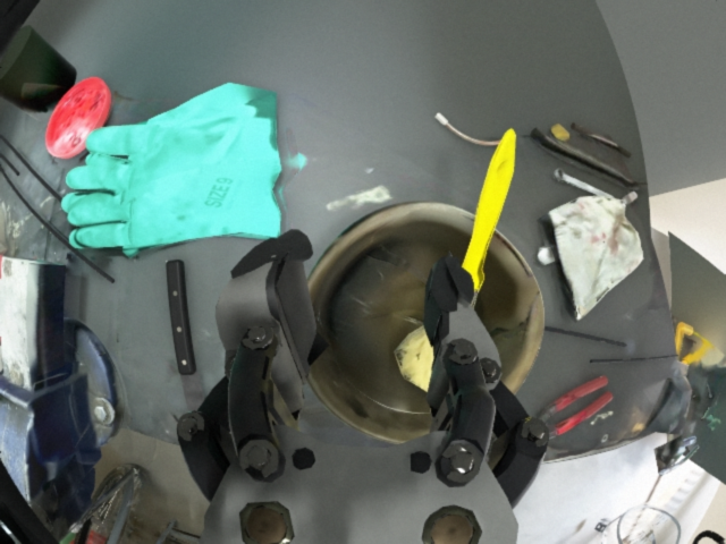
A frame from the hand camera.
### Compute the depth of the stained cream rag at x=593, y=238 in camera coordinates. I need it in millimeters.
I'd say 268 mm.

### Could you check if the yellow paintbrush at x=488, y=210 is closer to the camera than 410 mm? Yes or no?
yes

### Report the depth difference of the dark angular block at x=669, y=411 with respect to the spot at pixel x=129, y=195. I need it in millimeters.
It's 63 mm farther away.

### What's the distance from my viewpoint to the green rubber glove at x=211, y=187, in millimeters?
Estimated at 250 mm.

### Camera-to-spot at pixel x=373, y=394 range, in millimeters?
It's 251 mm away.

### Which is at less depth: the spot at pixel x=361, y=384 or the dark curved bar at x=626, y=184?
The spot at pixel x=361, y=384, it seems.

